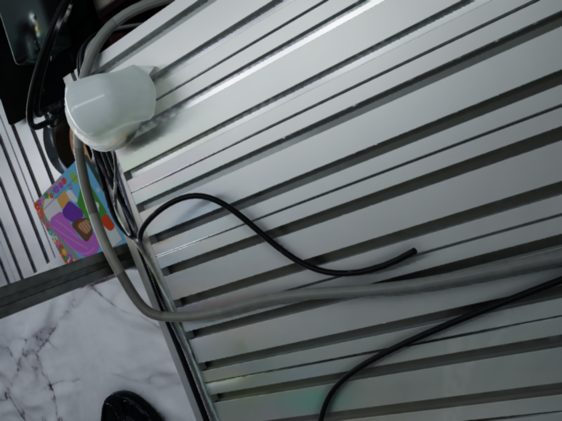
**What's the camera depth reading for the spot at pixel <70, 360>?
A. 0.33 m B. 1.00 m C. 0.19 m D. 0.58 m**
B

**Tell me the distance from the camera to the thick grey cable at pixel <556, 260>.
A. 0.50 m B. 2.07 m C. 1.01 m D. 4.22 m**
A

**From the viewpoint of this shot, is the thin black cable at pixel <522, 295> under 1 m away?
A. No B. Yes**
B

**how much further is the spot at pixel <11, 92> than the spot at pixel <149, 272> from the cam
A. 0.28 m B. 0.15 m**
B

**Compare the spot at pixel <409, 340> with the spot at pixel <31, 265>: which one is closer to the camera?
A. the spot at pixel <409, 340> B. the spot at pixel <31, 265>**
A

